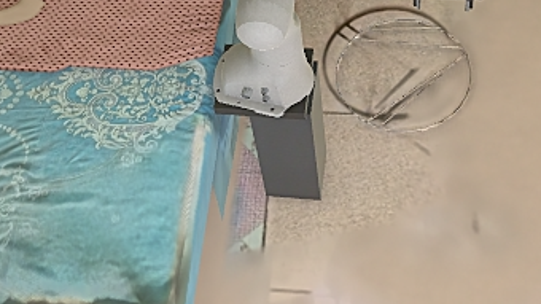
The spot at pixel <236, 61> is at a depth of 8.1 feet.
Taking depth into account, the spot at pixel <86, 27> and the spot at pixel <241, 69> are 1.5 feet apart.
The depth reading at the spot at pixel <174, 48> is 8.5 feet.
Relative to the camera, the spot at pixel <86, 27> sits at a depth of 8.7 feet.
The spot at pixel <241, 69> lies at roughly 8.0 feet from the camera.
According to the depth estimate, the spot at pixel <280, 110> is 8.1 feet from the camera.
